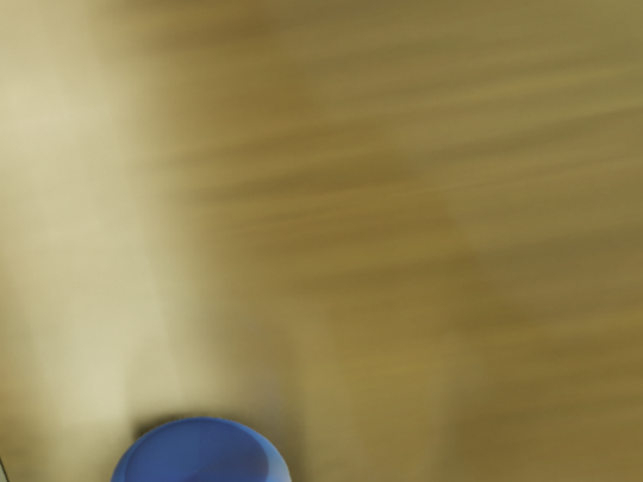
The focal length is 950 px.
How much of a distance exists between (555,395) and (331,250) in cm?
3.6

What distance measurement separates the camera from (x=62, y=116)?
0.097 metres

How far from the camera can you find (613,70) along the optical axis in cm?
10.3

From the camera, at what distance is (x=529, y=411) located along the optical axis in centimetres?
12.6

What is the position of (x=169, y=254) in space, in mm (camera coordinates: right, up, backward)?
(-18, -1, -108)

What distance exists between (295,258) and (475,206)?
0.021 meters

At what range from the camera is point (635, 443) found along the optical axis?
0.430 ft

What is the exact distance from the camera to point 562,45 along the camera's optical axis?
101 mm

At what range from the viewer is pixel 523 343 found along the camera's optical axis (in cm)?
12.1

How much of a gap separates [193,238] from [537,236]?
0.128 feet

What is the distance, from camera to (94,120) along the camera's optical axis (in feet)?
0.322

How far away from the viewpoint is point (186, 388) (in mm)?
118

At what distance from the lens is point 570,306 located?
118 millimetres

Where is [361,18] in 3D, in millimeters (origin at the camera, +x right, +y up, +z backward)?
(4, 23, -97)

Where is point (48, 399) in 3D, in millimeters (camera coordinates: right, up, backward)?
(-34, -20, -116)
